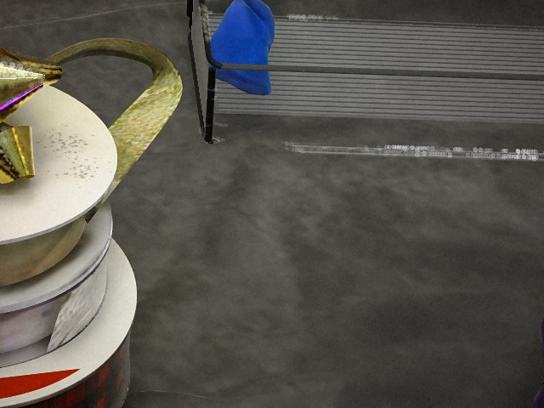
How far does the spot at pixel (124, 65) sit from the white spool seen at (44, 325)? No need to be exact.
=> 9in
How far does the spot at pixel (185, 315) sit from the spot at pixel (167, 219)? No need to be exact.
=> 2in
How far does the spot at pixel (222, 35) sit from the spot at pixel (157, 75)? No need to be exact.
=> 5in
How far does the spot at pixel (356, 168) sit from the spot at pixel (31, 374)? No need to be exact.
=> 8in
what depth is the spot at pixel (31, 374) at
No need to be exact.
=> 19in
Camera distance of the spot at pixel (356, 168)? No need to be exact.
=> 26in
